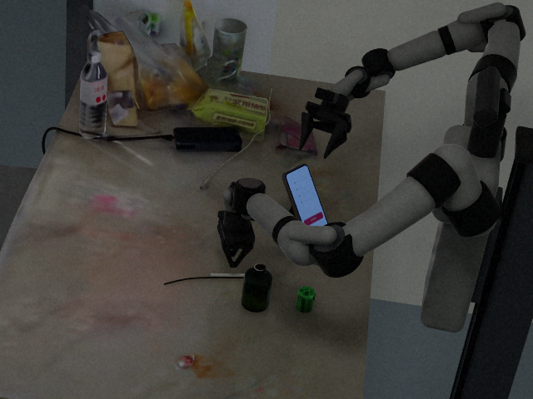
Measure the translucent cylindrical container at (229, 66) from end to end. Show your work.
Physical span ≈ 17.0 cm
Endpoints: (221, 80), (230, 18)
Apparent span = √((230 − 221)² + (80 − 18)²) = 63 px
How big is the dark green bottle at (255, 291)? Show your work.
Physical span ≈ 10.7 cm
Endpoints: (253, 312), (260, 263)
Apparent span = √((260 − 253)² + (312 − 263)²) = 49 px
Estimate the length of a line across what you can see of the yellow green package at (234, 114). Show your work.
Physical span ≈ 19.2 cm
Endpoints: (193, 107), (266, 120)
Apparent span = √((266 − 193)² + (120 − 107)²) = 74 px
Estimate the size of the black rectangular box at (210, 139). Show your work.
Physical span ≈ 16.9 cm
Endpoints: (174, 139), (241, 139)
Apparent span = 241 − 174 = 67 px
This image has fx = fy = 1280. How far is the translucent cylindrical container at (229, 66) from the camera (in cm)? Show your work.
Depth = focal length × physical span ÷ apparent span = 1280 × 17.0 ÷ 63 = 345.4 cm
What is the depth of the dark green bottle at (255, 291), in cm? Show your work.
Depth = focal length × physical span ÷ apparent span = 1280 × 10.7 ÷ 49 = 279.5 cm
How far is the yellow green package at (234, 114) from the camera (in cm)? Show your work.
Depth = focal length × physical span ÷ apparent span = 1280 × 19.2 ÷ 74 = 332.1 cm
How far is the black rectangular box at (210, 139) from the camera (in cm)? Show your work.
Depth = focal length × physical span ÷ apparent span = 1280 × 16.9 ÷ 67 = 322.9 cm
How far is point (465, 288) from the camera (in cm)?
261.1
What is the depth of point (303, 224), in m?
2.425
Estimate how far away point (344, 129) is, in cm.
276.7
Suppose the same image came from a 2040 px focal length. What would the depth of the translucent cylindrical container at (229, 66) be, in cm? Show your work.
Depth = focal length × physical span ÷ apparent span = 2040 × 17.0 ÷ 63 = 550.5 cm
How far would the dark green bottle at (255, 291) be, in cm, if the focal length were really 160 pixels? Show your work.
Depth = focal length × physical span ÷ apparent span = 160 × 10.7 ÷ 49 = 34.9 cm
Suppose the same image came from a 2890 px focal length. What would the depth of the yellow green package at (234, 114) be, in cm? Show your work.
Depth = focal length × physical span ÷ apparent span = 2890 × 19.2 ÷ 74 = 749.8 cm
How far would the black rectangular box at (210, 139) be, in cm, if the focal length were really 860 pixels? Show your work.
Depth = focal length × physical span ÷ apparent span = 860 × 16.9 ÷ 67 = 216.9 cm
